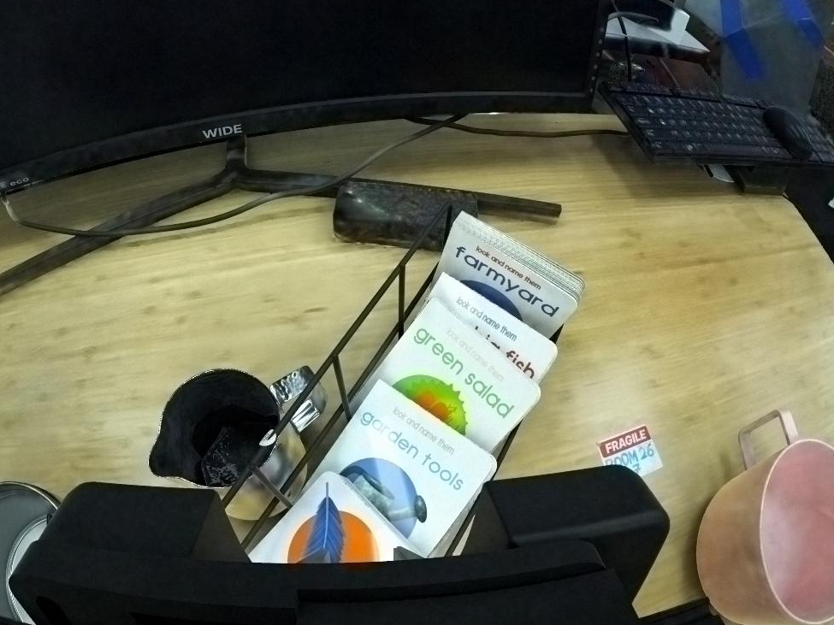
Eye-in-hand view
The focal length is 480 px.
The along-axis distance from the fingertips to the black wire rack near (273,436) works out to 2.7 inches.
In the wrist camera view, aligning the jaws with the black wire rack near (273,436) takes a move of 1.5 inches to the left and 0.1 inches up.
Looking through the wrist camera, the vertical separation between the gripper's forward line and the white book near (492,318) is 0.9 inches up.
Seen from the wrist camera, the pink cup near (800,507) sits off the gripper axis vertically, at 3.9 inches down.
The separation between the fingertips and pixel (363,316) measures 5.0 inches.
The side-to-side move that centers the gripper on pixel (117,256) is 8.8 inches to the left.
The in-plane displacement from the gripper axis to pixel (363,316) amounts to 0.2 inches to the right and 1.6 inches up.
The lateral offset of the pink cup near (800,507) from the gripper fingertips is 13.5 inches to the right.
